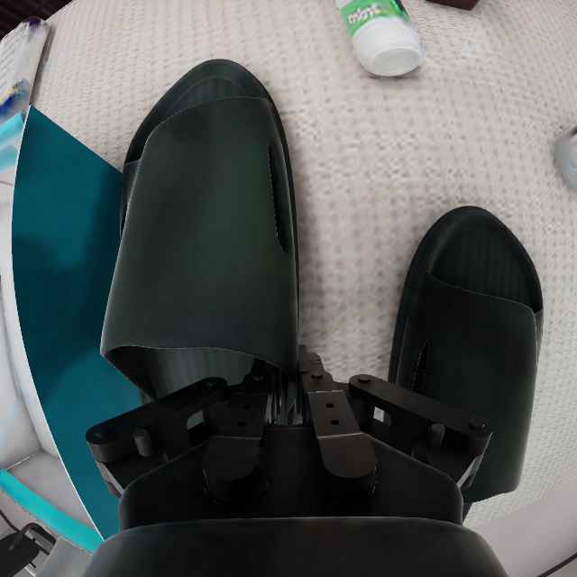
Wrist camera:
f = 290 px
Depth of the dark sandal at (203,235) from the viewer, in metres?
The dark sandal at (203,235) is at a depth of 0.105 m.
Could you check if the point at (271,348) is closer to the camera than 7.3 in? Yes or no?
yes
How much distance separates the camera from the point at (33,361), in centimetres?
The distance from the camera to the point at (33,361) is 9.2 cm.
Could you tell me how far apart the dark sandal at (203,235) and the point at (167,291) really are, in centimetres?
The dark sandal at (203,235) and the point at (167,291) sit about 2.5 cm from each other.
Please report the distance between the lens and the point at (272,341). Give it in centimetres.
The point at (272,341) appears at a camera distance of 11.1 cm.
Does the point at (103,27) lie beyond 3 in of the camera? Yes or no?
yes
